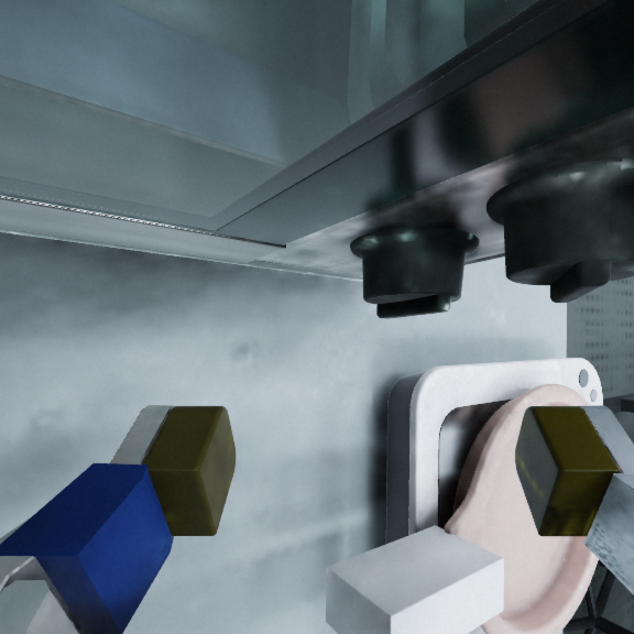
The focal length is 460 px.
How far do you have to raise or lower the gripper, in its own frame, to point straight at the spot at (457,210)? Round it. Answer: up by 3 centimetres
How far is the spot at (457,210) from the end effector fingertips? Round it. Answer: about 6 centimetres
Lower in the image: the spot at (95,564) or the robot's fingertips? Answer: the spot at (95,564)
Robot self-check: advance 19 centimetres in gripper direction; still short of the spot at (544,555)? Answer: no
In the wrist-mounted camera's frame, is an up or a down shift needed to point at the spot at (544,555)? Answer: down
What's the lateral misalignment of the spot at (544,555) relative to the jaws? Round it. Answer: right by 10 centimetres
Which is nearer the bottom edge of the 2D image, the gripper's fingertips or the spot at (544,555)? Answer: the spot at (544,555)
